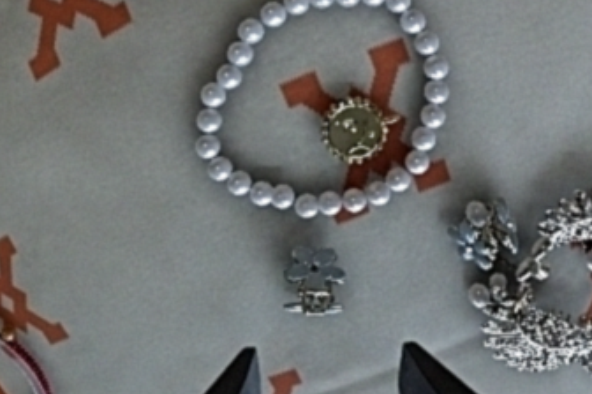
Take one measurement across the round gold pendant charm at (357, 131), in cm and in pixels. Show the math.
True size ≈ 2.0 cm
Opposite edges: (324, 112), (383, 146)
Size in the image = √((383 - 324)² + (146 - 112)²) = 68 px
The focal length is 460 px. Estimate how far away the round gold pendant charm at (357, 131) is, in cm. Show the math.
Distance = focal length · true size / size in the image = 460 · 2.0 / 68 = 13.5 cm
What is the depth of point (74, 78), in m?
0.13
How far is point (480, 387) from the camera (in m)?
0.17
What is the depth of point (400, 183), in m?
0.13
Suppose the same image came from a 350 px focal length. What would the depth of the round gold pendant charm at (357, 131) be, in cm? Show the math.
Distance = focal length · true size / size in the image = 350 · 2.0 / 68 = 10.3 cm
